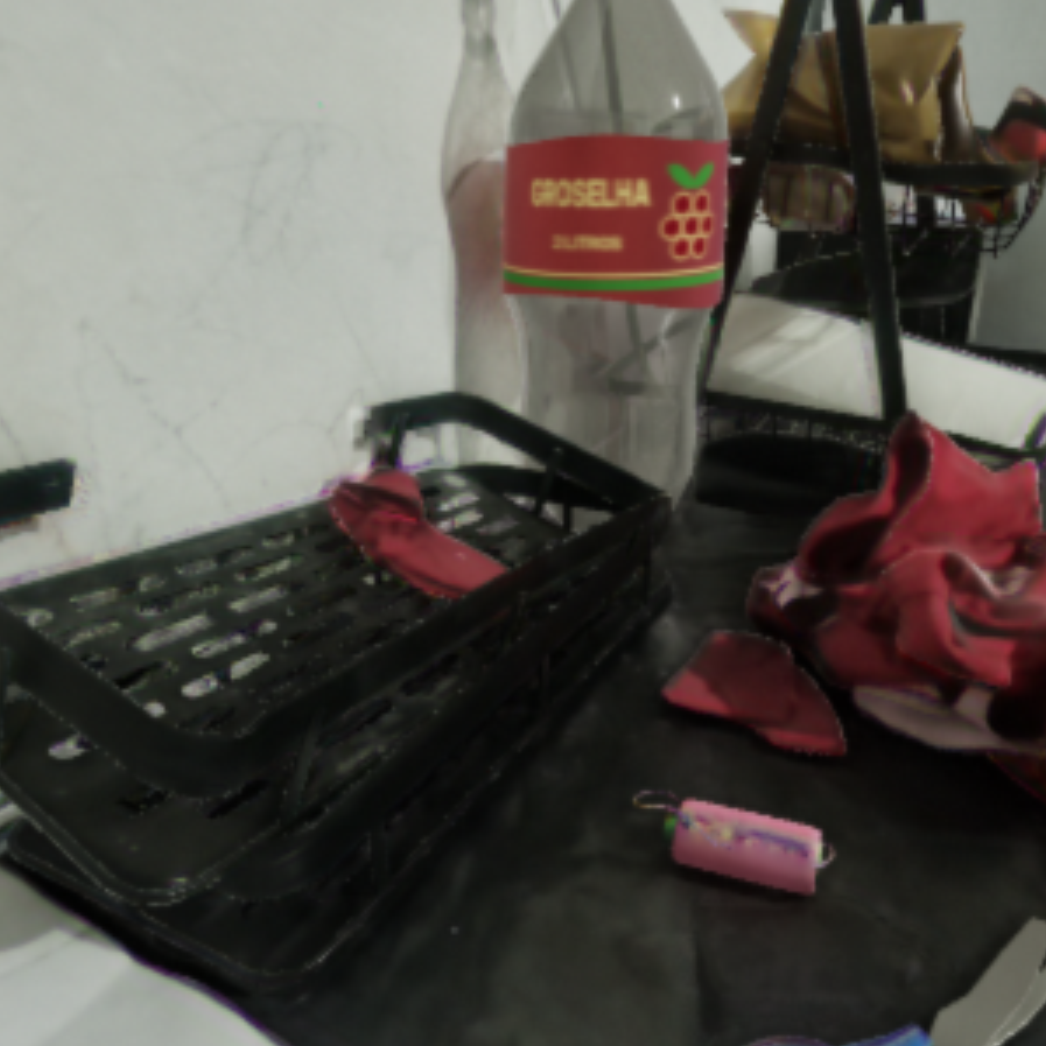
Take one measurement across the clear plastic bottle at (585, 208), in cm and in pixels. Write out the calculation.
Real size ≈ 11.6 cm
Edges: (503, 204), (727, 215)
Apparent size = √((727 − 503)² + (215 − 204)²) = 224 px
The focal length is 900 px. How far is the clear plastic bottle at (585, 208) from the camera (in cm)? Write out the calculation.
Distance = focal length × real size / apparent size = 900 × 11.6 / 224 = 46.6 cm
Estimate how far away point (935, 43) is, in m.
0.457
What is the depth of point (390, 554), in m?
0.389
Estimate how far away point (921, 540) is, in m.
0.393
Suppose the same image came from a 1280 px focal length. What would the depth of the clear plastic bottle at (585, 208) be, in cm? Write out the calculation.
Distance = focal length × real size / apparent size = 1280 × 11.6 / 224 = 66.3 cm
